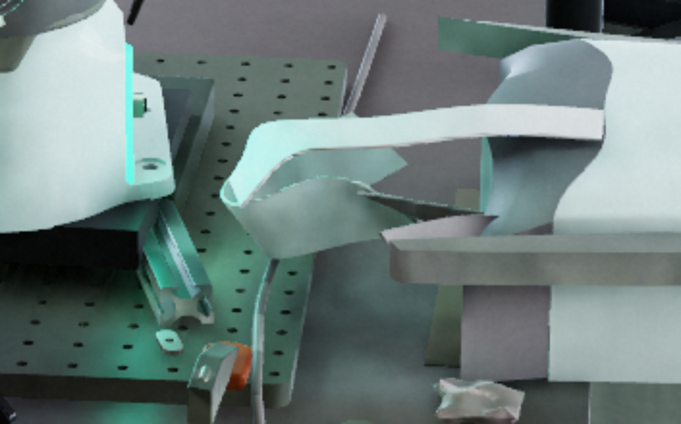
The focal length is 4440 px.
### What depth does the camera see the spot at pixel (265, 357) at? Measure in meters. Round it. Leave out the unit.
2.3

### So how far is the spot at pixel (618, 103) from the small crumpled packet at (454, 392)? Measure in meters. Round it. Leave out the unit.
0.2

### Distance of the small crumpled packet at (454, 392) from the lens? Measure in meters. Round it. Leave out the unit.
2.2

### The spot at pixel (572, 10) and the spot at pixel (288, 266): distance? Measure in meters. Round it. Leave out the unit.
0.3

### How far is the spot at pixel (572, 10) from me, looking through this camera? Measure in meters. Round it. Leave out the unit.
2.6

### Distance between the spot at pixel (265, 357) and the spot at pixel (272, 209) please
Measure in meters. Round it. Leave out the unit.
0.1

